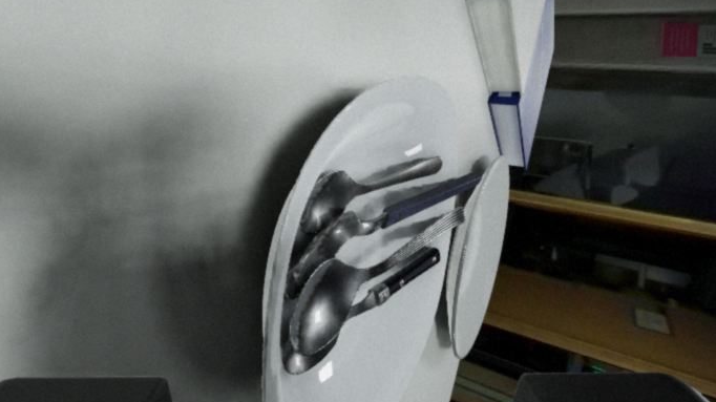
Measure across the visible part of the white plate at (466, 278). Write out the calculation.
True span ≈ 22.9 cm
Edge pixels: (455, 355), (494, 158)
Span in the image = √((494 − 455)² + (355 − 158)²) = 201 px
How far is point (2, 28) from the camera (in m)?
0.10
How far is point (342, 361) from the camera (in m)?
0.26
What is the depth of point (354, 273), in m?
0.24
